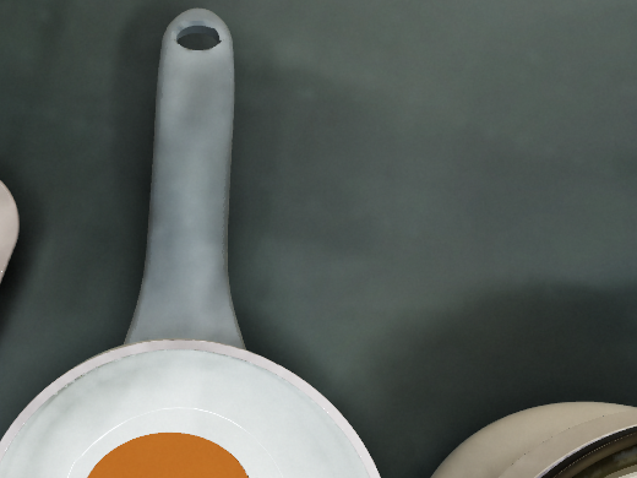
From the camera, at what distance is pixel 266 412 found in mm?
216

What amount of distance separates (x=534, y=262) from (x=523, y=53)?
0.067 m

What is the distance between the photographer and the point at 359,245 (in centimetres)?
23.1

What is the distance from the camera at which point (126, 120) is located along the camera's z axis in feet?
0.705

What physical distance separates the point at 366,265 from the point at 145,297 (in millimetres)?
74

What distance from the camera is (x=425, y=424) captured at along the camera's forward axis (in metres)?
0.234

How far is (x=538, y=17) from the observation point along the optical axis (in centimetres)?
24.7

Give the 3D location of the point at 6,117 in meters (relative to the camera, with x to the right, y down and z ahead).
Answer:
(-0.099, -0.039, 0.206)

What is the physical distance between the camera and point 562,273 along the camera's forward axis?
9.67 inches

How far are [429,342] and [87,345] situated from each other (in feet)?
0.355

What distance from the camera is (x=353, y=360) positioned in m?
0.229

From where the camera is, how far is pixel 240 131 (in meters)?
0.223

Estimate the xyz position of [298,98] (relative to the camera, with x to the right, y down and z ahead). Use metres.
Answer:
(-0.008, -0.045, 0.228)

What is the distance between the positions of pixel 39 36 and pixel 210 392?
126mm

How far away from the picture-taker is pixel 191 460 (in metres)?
0.135

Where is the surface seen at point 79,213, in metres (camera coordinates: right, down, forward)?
(-0.076, -0.008, 0.210)
